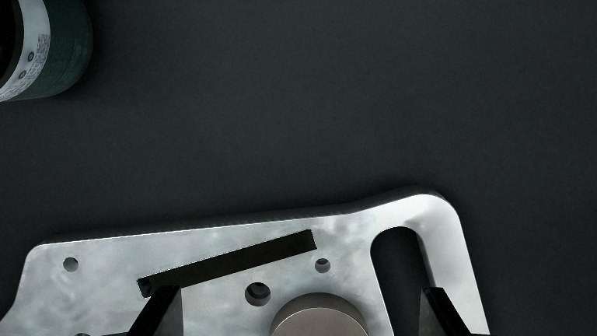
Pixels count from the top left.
Camera distance of the spot at pixel (x=462, y=298) in cm? Tell me briefly.
Answer:
27.9 cm from the camera.
Compute the norm of the vector from the spot at pixel (x=462, y=298) to the spot at pixel (x=567, y=38). (in cm) Answer in a sentence.
Answer:
It's about 14.7 cm.
distance camera the spot at pixel (x=8, y=335)
(in cm) Answer in a sentence.
Answer:
It's roughly 28.7 cm from the lens.
What depth does the camera see the spot at pixel (x=567, y=38) at in cm? Tell me briefly.
Answer:
Maybe 27.4 cm.
Could you estimate how far the spot at pixel (x=31, y=281) is from the camera in cm? Tell me briefly.
Answer:
28.1 cm, roughly.
